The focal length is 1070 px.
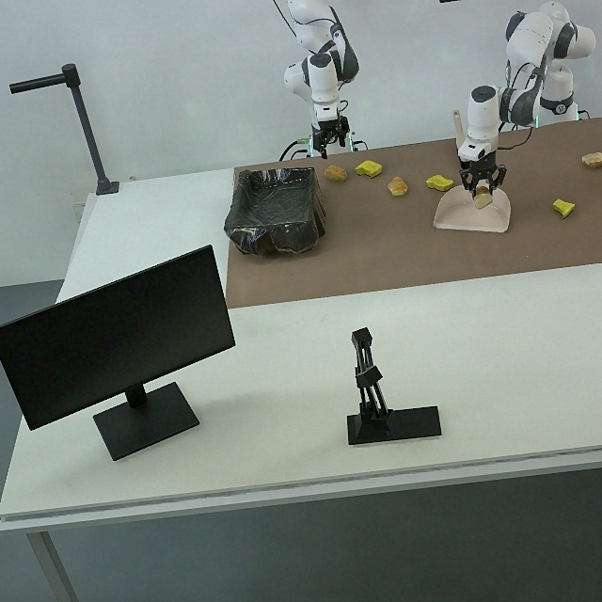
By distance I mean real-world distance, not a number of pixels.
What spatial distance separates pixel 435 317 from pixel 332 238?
51.8 cm

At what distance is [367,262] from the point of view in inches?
126.74

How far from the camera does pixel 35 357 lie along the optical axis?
2527 millimetres

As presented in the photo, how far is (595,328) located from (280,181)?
1.17 m

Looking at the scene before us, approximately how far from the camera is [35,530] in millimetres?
2620

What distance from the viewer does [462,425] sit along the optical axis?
264.0 cm

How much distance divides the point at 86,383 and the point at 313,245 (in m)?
0.94

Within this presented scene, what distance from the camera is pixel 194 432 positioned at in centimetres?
275.8

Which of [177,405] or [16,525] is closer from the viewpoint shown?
[16,525]

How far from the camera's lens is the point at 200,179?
3744 millimetres

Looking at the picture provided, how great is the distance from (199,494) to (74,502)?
31.1cm

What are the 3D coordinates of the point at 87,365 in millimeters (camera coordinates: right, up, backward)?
(-518, -157, -2605)

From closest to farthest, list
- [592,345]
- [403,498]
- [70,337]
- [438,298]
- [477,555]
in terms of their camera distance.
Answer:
1. [70,337]
2. [592,345]
3. [438,298]
4. [477,555]
5. [403,498]

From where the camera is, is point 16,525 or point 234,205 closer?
point 16,525

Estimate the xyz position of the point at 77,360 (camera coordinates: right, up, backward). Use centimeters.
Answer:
(-53.9, -14.4, -258.4)

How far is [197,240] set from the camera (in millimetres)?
3448

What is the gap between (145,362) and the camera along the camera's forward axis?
2.68 metres

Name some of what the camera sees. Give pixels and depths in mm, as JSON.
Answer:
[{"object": "bin", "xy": [285, 210], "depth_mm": 3368}]
